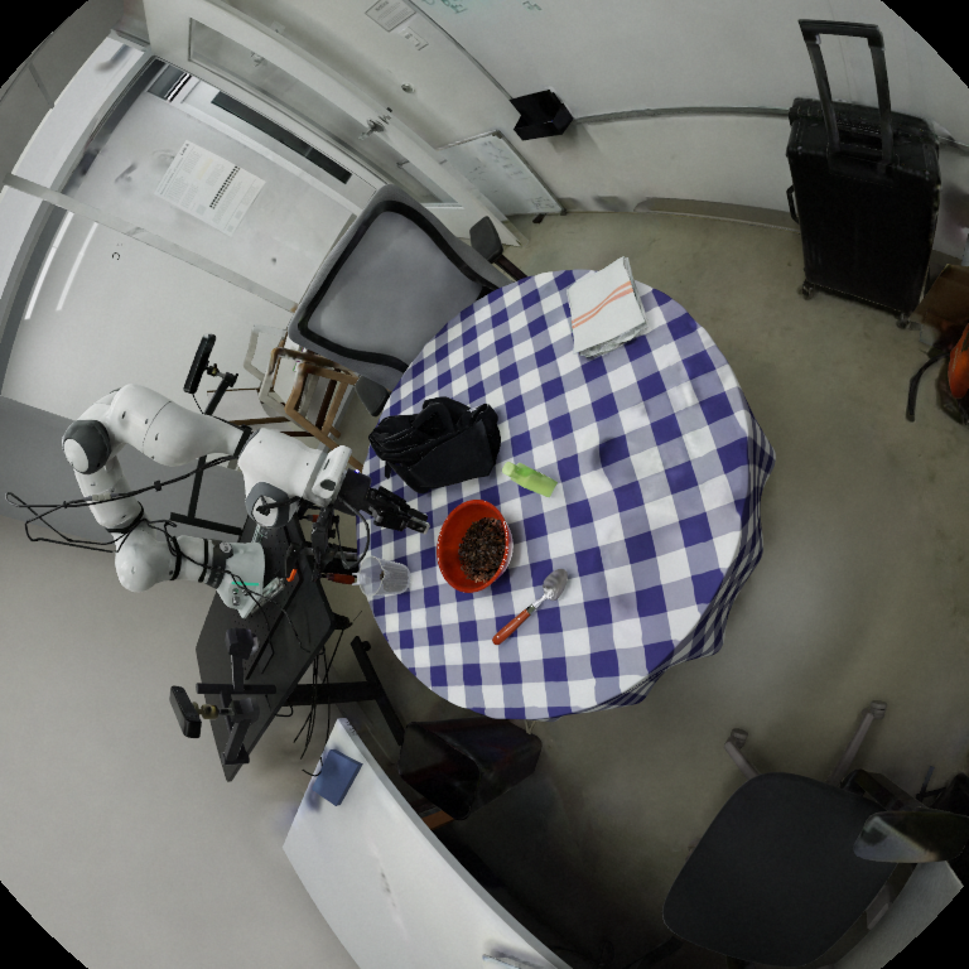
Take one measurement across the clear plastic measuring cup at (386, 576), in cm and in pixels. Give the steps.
Actual size ≈ 11.4 cm
Edge pixels: (357, 576), (410, 576)
Size in pixels = 410 - 357 = 53 px
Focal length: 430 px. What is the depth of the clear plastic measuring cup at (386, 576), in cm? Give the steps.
Distance = focal length · actual size / size in pixels = 430 · 11.4 / 53 = 92.5 cm
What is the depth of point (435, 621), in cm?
82.6
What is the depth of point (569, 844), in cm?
115.3
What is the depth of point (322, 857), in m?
0.878
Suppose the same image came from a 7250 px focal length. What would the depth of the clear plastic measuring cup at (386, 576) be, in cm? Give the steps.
Distance = focal length · actual size / size in pixels = 7250 · 11.4 / 53 = 1559.4 cm
